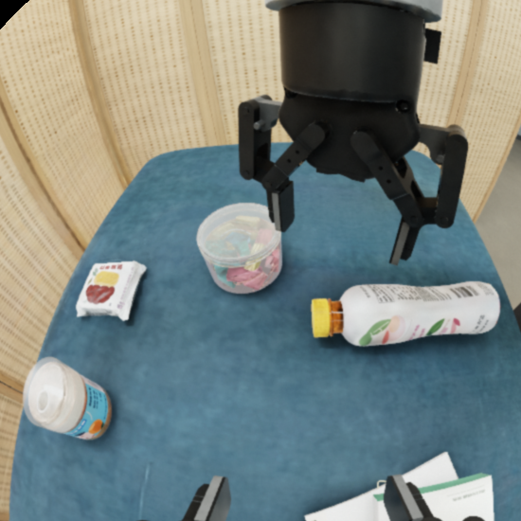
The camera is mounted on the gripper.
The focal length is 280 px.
Question: Point x=430, y=302 is how far from the camera? Tell me briefly.
Answer: Close to 0.264 m.

Question: need to line up on the white snack packet, how much each way
Answer in a sentence.
Answer: Shift 0.270 m to the left and 0.101 m up.

Question: Need the left-right offset of the jar seen at x=95, y=397 wrt the fingertips. Tell me briefly.
Answer: Just about 0.218 m to the left.

Question: Operator check: the white bottle seen at x=391, y=306 left or right of TCP? Tell me briefly.
Answer: Going by the photo, right.

Question: Does pointing the jaws straight at the white bottle seen at x=391, y=306 require an upward or a downward shift in the gripper camera image? Tell me briefly.
Answer: Up, toward the white bottle seen at x=391, y=306.

Question: Is moving up or moving down in the wrist cam view what aims the gripper at point x=135, y=504? Tell me briefly.
Answer: Down in the wrist-cam view.

Question: Compute the up-down displacement of point x=327, y=253 from the gripper's pointing axis in the gripper's frame. Tell me briefly.
Answer: A correction of 0.153 m up.

Question: left or right of the jaws: point x=135, y=504
Tell me briefly.
Answer: Easy: left.

